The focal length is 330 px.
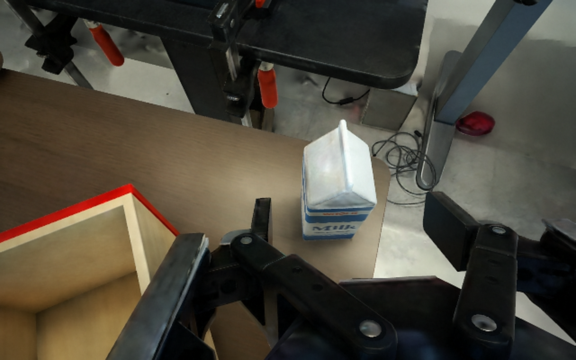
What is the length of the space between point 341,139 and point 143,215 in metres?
0.114

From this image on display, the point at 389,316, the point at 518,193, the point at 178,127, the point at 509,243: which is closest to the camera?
the point at 389,316

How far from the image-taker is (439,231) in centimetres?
14.8

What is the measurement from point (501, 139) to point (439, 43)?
0.460 meters

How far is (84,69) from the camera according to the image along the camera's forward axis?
125.2cm

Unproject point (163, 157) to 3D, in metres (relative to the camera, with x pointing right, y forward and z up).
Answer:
(-0.108, 0.282, 0.020)

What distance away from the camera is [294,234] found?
9.94 inches

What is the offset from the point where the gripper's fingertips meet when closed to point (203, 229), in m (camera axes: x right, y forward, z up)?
(-0.096, 0.082, -0.026)

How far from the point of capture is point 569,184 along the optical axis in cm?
103.7

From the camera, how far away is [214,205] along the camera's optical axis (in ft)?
0.862

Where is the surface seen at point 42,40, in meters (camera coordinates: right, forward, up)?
(-0.301, 0.399, 0.170)

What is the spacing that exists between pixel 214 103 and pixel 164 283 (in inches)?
21.32

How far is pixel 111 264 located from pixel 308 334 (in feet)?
0.594

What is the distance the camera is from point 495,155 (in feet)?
3.551

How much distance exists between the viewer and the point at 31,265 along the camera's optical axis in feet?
0.584

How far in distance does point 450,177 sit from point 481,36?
0.420 m

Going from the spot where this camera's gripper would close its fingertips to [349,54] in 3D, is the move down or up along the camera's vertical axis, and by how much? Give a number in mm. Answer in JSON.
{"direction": "up", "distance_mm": 135}

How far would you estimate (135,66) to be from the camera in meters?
1.258

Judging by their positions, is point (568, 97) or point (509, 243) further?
point (568, 97)

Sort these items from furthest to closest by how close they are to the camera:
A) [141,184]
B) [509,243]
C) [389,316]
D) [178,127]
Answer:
[178,127], [141,184], [509,243], [389,316]

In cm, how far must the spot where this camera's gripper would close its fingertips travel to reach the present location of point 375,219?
9.5

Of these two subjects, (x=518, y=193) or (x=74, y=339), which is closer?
(x=74, y=339)

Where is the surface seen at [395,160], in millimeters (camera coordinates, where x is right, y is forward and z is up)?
(356, 1077, 64)

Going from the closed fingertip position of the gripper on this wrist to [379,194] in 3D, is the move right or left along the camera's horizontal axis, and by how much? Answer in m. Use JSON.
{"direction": "right", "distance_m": 0.044}

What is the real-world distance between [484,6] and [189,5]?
4.906 feet

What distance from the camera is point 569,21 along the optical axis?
4.391ft
